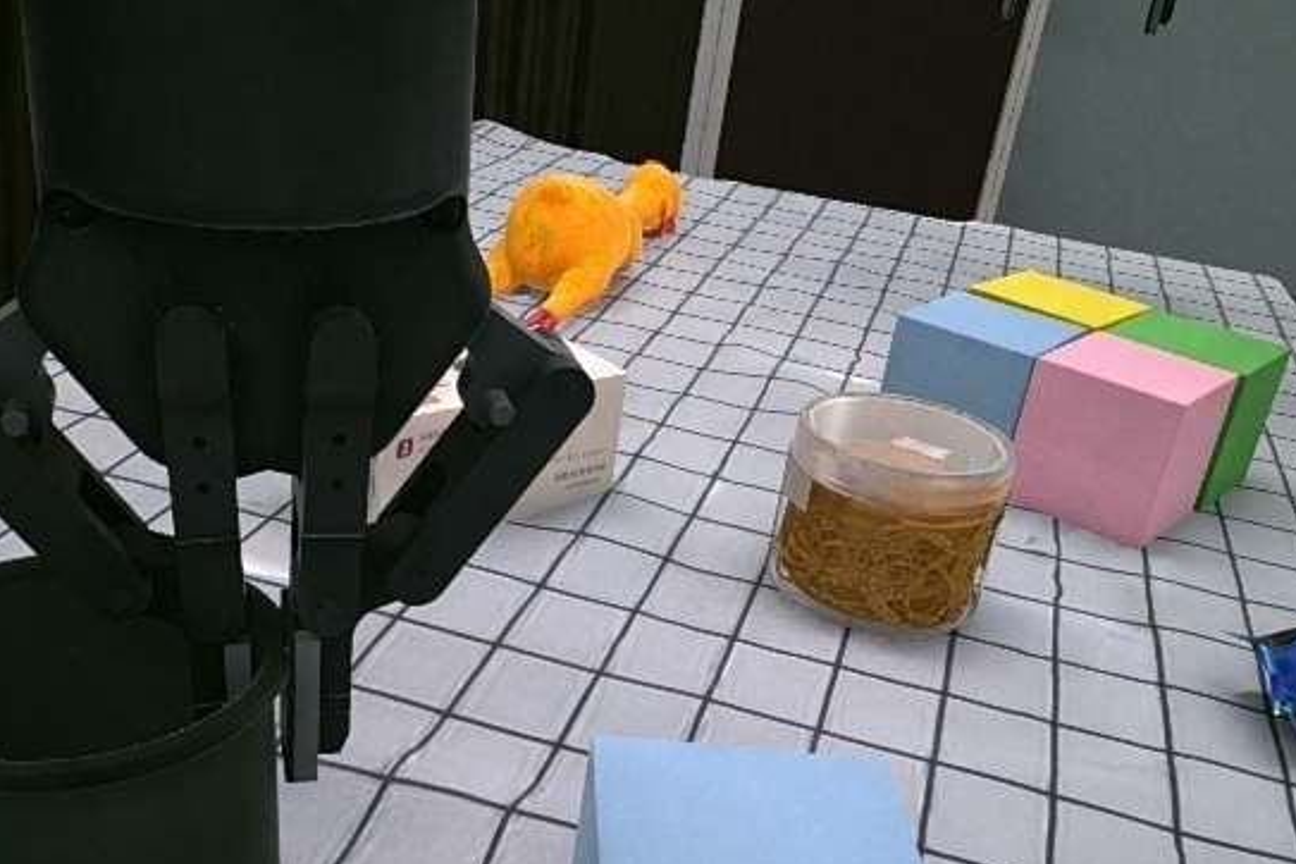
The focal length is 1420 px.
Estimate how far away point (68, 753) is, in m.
0.342
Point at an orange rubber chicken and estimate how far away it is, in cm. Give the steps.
Location: (566, 211)
Endpoints: (533, 181), (615, 271)
Span in pixels = √((615 - 533)² + (271 - 181)²) = 122 px
True span ≈ 7.5 cm
Distance = focal length × true span / span in pixels = 1420 × 7.5 / 122 = 87.3 cm
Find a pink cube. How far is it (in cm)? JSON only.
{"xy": [1096, 395], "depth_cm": 62.7}
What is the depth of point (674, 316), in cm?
87.0
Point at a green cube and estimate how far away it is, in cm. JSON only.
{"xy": [1196, 342], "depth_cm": 68.7}
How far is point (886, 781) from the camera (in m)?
0.327
